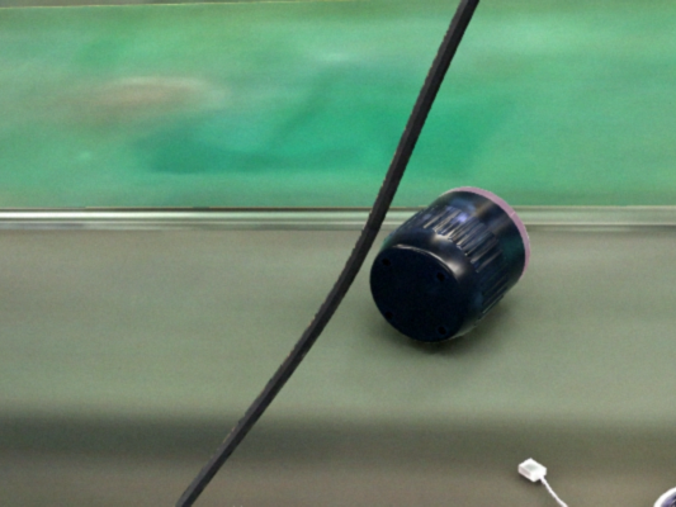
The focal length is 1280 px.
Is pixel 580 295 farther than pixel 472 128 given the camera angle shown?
No

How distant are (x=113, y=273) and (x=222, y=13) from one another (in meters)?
0.423

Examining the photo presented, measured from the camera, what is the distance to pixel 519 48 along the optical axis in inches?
37.17

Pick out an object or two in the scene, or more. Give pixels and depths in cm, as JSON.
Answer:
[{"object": "feeder cord", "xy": [436, 66], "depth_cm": 24.5}]

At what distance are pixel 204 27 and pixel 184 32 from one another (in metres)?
0.018

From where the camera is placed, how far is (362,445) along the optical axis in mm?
548

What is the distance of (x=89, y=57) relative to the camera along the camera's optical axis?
0.984 m

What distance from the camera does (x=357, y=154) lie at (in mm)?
798

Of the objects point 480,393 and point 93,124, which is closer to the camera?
point 480,393

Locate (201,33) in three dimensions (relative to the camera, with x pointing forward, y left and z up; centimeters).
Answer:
(101.8, 10.9, 17.5)

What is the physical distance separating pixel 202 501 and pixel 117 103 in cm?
44.0

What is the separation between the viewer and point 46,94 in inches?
36.24

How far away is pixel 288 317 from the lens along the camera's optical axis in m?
0.643

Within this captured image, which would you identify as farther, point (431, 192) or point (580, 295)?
point (431, 192)

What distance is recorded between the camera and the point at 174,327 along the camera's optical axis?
64.1cm

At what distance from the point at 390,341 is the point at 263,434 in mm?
90

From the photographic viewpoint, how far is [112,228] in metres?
0.738

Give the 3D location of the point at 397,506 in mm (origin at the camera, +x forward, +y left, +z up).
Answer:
(512, -24, -101)
